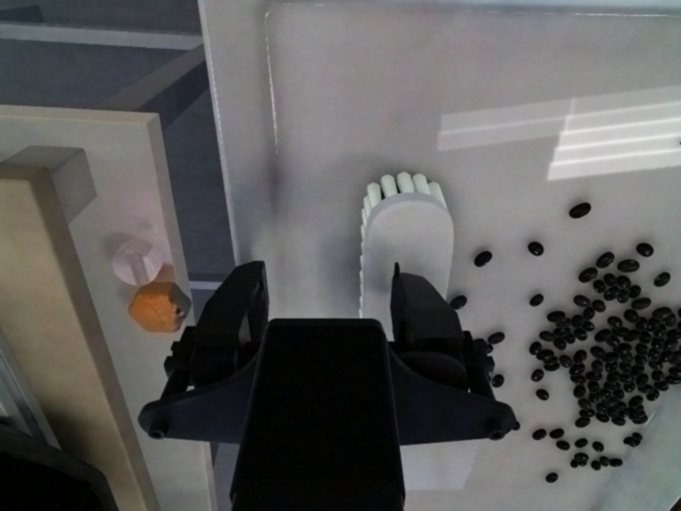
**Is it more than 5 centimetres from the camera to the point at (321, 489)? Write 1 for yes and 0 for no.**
1

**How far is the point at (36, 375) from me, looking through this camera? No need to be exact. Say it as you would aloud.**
Twenty-five centimetres

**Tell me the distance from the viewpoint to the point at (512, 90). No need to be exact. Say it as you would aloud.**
Sixteen centimetres

